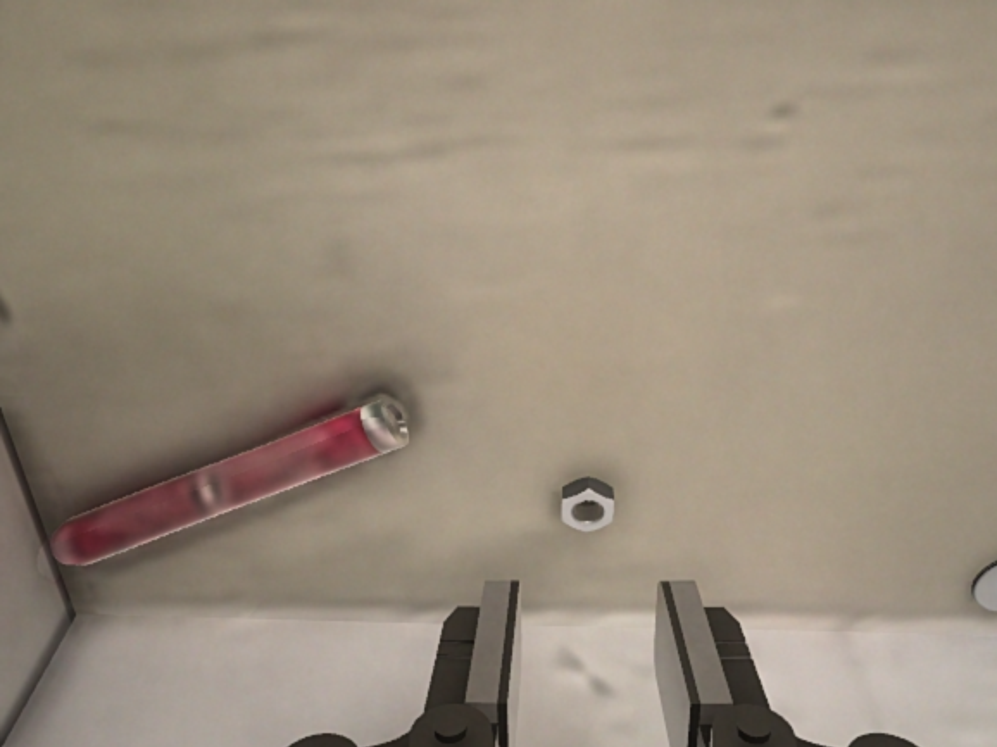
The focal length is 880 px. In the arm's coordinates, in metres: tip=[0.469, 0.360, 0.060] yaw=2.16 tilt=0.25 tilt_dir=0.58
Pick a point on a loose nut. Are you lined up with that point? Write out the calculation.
Loose nut: at (580, 513)
Going straight down, the gripper lands at: (583, 473)
Offset right in the image ≈ 0.000 m
Offset up in the image ≈ -0.009 m
Image right, in the arm's axes = (cos(yaw), sin(yaw)) = (cos(2.16), sin(2.16)) = (-0.556, 0.831)
Image up, in the arm's axes = (-sin(yaw), cos(yaw)) = (-0.831, -0.556)
Move = offset right × image right + offset up × image up = 0.000 × (-0.556, 0.831) + (-0.009) × (-0.831, -0.556) = (0.007, 0.005) m
Target = tip + move = (0.469, 0.360) + (0.007, 0.005) = (0.476, 0.365) m
Distance to move = √(0.007² + 0.005²) = 0.009 m
Lined up (within 0.02 m)? 0.009 < 0.02, so yes
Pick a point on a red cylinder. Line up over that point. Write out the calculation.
Red cylinder: at (99, 530)
Going straight down, the gripper lands at: (583, 473)
Offset right in the image ≈ -0.112 m
Offset up in the image ≈ -0.008 m
Image right, in the arm's axes = (cos(yaw), sin(yaw)) = (cos(2.16), sin(2.16)) = (-0.556, 0.831)
Image up, in the arm's axes = (-sin(yaw), cos(yaw)) = (-0.831, -0.556)
Move = offset right × image right + offset up × image up = -0.112 × (-0.556, 0.831) + (-0.008) × (-0.831, -0.556) = (0.069, -0.089) m
Target = tip + move = (0.469, 0.360) + (0.069, -0.089) = (0.538, 0.271) m
Distance to move = √(0.069² + (-0.089)²) = 0.113 m
Lined up before moving (within 0.02 m)? 0.113 ≥ 0.02, so no
